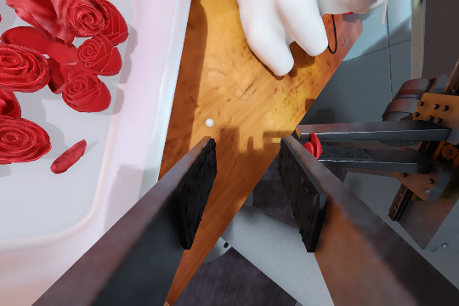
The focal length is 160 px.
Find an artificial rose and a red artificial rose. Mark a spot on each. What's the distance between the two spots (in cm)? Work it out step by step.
Artificial rose: pixel (27, 65), depth ≈ 10.3 cm
Red artificial rose: pixel (43, 22), depth ≈ 10.4 cm
Offset across the image ≈ 3.0 cm
Depth offset = 10.4 − 10.3 = 0.1 cm
Distance = √(offset across the image² + depth offset²) = √(3.0² + 0.1²) = 3.0 cm
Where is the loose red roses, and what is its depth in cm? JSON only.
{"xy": [62, 72], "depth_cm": 12.5}
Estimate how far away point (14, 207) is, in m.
0.116
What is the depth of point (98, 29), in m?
0.124
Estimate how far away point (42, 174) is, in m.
0.124
